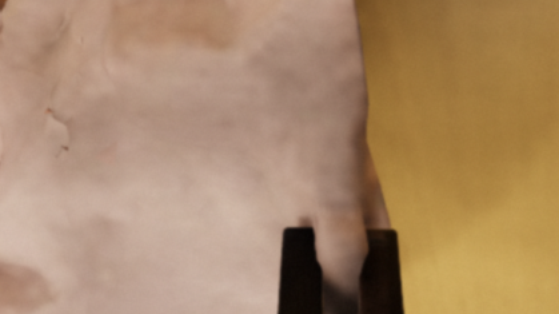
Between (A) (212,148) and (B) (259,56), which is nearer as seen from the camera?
(B) (259,56)

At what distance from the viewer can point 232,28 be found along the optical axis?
0.356ft

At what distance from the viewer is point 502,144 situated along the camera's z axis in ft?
0.618

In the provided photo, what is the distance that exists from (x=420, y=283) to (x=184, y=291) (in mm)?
112

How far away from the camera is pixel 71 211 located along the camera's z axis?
0.137 meters

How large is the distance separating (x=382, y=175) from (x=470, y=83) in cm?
4.1

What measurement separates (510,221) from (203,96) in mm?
133

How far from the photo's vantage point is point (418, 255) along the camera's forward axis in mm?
228

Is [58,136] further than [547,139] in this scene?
No

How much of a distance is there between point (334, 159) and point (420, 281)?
138 millimetres

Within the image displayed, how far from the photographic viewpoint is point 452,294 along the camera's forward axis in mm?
244

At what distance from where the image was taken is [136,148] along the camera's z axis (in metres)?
0.133

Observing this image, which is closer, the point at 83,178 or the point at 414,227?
the point at 83,178

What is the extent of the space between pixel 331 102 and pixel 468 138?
8.7 cm

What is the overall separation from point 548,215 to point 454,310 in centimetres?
6.1

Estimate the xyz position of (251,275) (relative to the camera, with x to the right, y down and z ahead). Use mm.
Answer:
(-6, 26, 152)

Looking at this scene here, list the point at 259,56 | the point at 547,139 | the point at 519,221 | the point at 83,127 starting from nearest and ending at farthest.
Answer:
the point at 259,56 < the point at 83,127 < the point at 547,139 < the point at 519,221

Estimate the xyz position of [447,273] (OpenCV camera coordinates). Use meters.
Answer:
(0.058, 0.040, 0.235)

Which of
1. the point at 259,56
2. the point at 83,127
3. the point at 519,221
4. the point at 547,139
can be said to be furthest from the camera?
the point at 519,221

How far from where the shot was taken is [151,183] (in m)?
0.140

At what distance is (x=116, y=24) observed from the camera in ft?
0.377

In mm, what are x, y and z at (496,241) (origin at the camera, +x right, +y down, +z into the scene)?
(71, 27, 220)

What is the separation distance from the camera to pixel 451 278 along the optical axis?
0.237 metres
